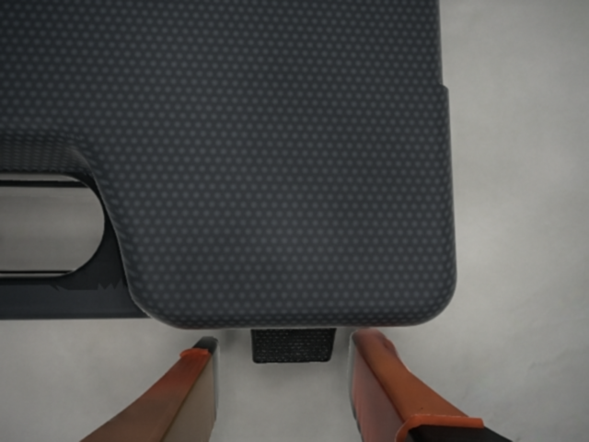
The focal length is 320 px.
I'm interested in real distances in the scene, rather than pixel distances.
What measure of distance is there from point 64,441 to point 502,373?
6.68 inches

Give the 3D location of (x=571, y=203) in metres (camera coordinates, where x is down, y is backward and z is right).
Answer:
(-0.007, -0.139, 0.118)

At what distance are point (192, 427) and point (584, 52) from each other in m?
0.21

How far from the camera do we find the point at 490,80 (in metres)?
0.14

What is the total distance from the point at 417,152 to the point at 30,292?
0.10m

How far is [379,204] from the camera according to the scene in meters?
0.07

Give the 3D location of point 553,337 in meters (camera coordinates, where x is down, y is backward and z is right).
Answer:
(0.048, -0.134, 0.107)

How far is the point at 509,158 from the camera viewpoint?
138 mm

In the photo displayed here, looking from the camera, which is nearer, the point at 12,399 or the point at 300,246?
the point at 300,246

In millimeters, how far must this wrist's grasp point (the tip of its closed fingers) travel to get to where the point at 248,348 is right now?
21

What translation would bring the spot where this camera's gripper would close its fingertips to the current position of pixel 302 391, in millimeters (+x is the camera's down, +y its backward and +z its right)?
(18, -14, 6)

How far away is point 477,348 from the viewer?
0.13 meters

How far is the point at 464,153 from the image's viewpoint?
0.14m

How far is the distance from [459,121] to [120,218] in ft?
0.44

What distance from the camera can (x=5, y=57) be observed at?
0.07 metres

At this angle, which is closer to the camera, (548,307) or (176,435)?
(176,435)

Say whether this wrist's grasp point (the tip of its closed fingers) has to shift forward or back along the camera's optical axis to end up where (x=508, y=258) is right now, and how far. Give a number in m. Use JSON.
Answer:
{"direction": "forward", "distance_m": 0.024}

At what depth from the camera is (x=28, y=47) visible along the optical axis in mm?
68

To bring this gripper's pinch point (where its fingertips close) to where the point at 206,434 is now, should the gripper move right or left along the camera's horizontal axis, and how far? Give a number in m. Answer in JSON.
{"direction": "left", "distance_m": 0.022}

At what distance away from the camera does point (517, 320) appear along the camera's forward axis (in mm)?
133

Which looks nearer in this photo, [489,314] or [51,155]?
[51,155]

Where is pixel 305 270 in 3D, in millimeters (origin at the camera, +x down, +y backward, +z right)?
(10, -68, 2)

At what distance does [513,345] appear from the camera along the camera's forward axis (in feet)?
0.43

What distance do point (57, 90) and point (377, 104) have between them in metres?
0.07

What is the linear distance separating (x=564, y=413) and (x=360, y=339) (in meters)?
0.10
